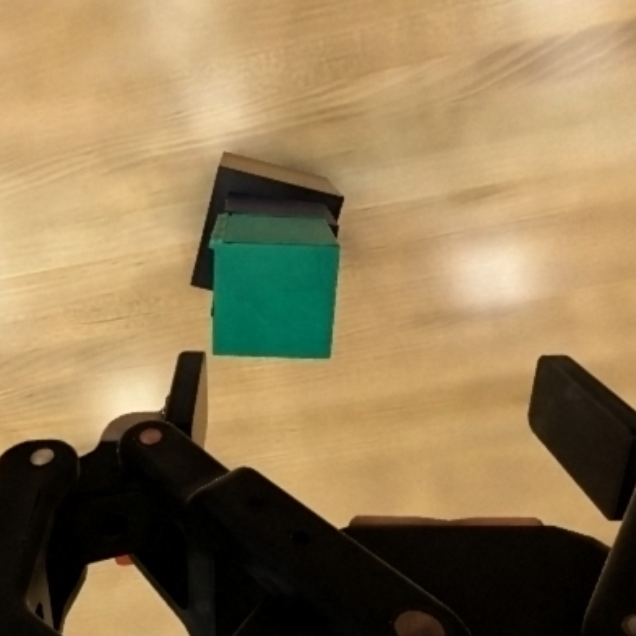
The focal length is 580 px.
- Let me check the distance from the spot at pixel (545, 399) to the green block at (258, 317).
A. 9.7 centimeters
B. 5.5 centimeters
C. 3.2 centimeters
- A. 9.7 centimeters
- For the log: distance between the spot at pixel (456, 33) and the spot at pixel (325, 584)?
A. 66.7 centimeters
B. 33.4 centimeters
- B. 33.4 centimeters
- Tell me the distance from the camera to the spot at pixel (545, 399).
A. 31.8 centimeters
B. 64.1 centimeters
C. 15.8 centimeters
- C. 15.8 centimeters
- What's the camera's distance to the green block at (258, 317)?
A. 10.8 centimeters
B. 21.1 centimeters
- B. 21.1 centimeters
